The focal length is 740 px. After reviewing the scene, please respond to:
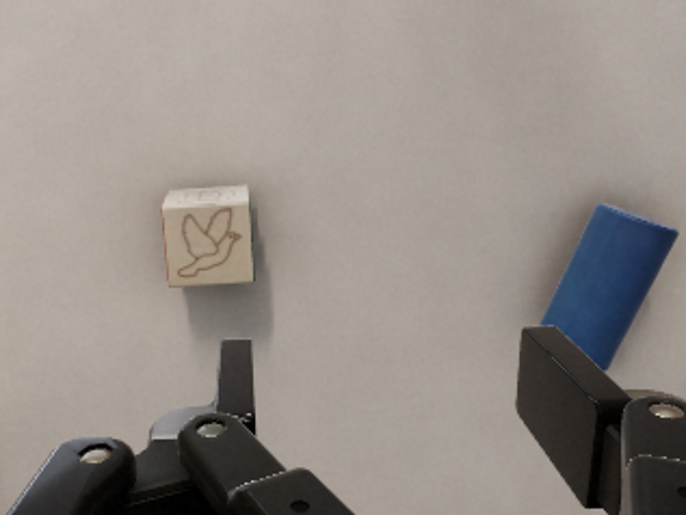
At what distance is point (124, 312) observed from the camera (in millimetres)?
289

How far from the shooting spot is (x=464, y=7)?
275 millimetres

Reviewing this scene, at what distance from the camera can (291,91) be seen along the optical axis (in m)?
0.274

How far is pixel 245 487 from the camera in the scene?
97mm

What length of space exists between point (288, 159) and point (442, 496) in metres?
0.165

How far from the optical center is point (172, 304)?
0.291 meters

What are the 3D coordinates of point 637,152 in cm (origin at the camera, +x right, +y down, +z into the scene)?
(10.7, -3.9, 30.0)

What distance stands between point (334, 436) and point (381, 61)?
154mm

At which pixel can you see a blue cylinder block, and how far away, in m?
(596, 314), 0.286 m

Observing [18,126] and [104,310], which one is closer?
[18,126]

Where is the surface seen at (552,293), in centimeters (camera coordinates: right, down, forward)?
(8.1, 1.5, 31.2)

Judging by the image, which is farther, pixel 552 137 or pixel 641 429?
pixel 552 137

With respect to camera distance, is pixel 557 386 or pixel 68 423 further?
pixel 68 423

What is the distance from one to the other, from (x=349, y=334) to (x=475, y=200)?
7.1cm

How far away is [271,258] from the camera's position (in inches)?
11.48

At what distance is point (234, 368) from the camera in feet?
0.479

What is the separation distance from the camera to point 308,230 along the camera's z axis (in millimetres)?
290

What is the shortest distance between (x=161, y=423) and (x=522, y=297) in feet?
0.682
